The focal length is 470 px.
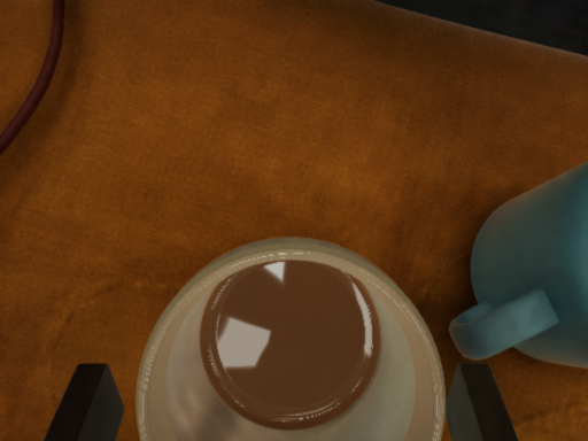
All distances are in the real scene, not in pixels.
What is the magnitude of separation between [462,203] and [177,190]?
5.59 inches

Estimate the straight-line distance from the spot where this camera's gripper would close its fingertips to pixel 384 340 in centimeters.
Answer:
8.3

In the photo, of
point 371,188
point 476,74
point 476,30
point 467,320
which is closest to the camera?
point 467,320

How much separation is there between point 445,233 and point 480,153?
0.05 m

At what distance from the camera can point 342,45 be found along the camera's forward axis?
0.26 metres

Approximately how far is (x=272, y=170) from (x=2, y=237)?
5.37 inches

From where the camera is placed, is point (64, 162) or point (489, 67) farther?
point (489, 67)

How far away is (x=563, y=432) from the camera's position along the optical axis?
0.729ft

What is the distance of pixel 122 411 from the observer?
126 millimetres

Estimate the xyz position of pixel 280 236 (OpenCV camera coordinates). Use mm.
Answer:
(-6, 8, 229)

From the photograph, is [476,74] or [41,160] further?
[476,74]

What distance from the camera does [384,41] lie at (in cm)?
26.2

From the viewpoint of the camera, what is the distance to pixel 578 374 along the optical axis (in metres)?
0.23

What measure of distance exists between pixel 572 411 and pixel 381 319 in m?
0.11

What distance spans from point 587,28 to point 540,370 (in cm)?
72.6

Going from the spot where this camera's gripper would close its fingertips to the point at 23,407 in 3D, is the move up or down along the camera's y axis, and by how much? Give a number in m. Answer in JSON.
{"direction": "down", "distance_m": 0.052}

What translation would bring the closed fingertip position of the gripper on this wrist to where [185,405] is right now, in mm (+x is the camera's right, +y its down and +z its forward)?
(-36, 30, 34)

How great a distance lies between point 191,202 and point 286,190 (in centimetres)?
4.7

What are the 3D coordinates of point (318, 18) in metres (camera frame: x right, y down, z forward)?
(0.014, -0.112, 0.263)

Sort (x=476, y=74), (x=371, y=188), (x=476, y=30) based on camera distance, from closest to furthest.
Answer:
1. (x=371, y=188)
2. (x=476, y=74)
3. (x=476, y=30)

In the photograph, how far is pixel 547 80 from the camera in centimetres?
26.4

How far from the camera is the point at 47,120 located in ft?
0.79

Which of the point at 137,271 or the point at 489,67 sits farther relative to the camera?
the point at 489,67

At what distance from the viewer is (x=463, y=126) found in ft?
0.82

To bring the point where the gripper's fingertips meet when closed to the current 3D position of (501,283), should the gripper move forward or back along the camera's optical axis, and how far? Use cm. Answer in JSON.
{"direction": "forward", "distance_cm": 6.4}

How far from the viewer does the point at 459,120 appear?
0.25 metres

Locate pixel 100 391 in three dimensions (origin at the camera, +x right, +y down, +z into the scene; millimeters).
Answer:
(-46, 41, 112)
